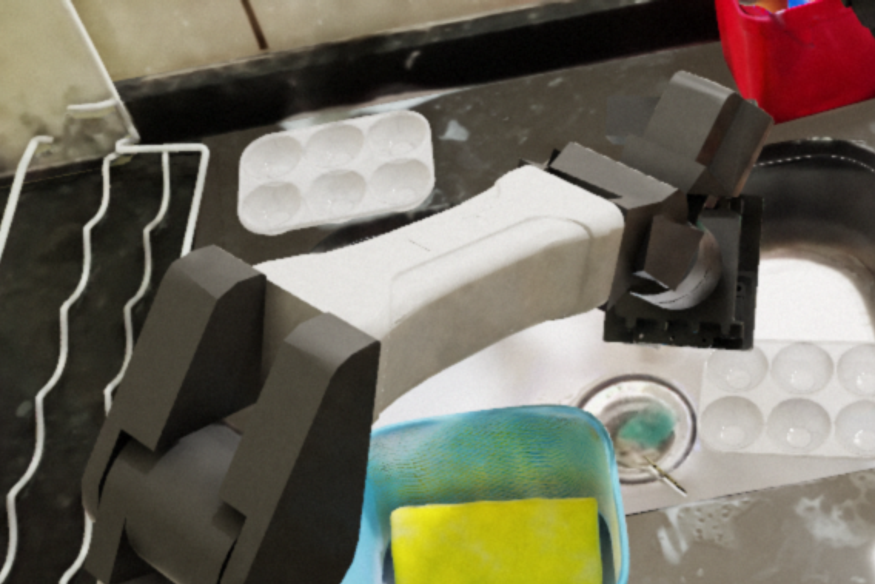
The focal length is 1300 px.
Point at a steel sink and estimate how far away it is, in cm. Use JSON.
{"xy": [824, 211], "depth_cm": 106.6}
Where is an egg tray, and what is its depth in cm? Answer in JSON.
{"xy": [797, 404], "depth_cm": 98.7}
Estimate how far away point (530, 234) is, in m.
0.573
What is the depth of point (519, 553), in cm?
75.4
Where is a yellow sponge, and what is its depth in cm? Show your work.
Pixel: (564, 540)
Edge pixels: (393, 561), (600, 547)
Apparent span = √((600 - 393)² + (561 - 547)²) = 207 px
Actual span ≈ 12.2 cm
Depth = focal length × actual span / apparent span = 1300 × 12.2 / 207 = 76.6 cm
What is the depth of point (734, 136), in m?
0.700
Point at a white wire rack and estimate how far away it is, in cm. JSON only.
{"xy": [131, 128], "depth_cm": 103.6}
